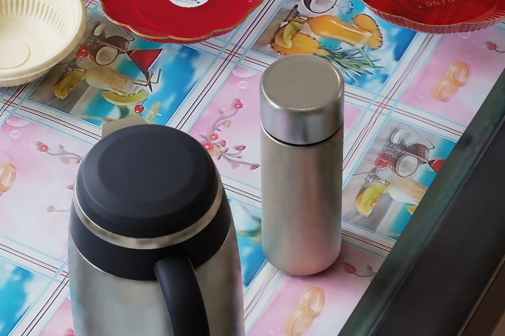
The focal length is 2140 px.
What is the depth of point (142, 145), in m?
1.47
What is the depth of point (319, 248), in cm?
176.7
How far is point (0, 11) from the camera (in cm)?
200.4
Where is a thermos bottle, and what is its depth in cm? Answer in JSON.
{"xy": [303, 204], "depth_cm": 172.1}
